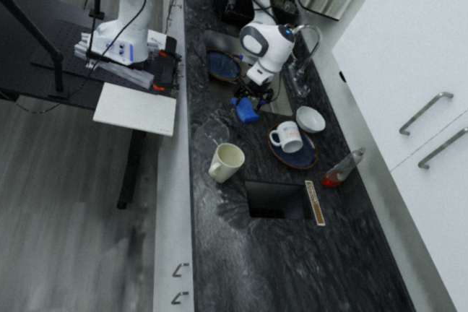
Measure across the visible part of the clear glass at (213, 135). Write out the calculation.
True size ≈ 12.7 cm
Edge pixels: (197, 150), (225, 125)
Size in pixels = sqrt((225 - 197)^2 + (150 - 125)^2) = 38 px
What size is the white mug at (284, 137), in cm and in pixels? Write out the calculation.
True size ≈ 11.9 cm
Edge pixels: (280, 124), (290, 153)
Size in pixels = sqrt((290 - 280)^2 + (153 - 124)^2) = 31 px
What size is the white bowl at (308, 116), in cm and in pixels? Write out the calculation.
True size ≈ 13.8 cm
Edge pixels: (298, 108), (320, 130)
Size in pixels = sqrt((320 - 298)^2 + (130 - 108)^2) = 31 px
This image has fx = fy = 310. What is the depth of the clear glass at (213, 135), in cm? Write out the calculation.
Distance from the camera = focal length * true size / size in pixels = 310 * 12.7 / 38 = 103.6 cm
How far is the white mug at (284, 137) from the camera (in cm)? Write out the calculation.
Distance from the camera = focal length * true size / size in pixels = 310 * 11.9 / 31 = 119.0 cm
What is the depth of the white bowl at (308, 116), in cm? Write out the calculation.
Distance from the camera = focal length * true size / size in pixels = 310 * 13.8 / 31 = 138.0 cm
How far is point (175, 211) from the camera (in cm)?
119.3
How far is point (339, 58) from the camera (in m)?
0.844
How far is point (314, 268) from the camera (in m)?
0.975
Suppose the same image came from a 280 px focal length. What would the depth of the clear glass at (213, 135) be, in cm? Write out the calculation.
Distance from the camera = focal length * true size / size in pixels = 280 * 12.7 / 38 = 93.6 cm
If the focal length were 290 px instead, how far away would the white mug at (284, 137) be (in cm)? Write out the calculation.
Distance from the camera = focal length * true size / size in pixels = 290 * 11.9 / 31 = 111.3 cm
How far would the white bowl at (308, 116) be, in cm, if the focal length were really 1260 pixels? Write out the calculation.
Distance from the camera = focal length * true size / size in pixels = 1260 * 13.8 / 31 = 560.9 cm
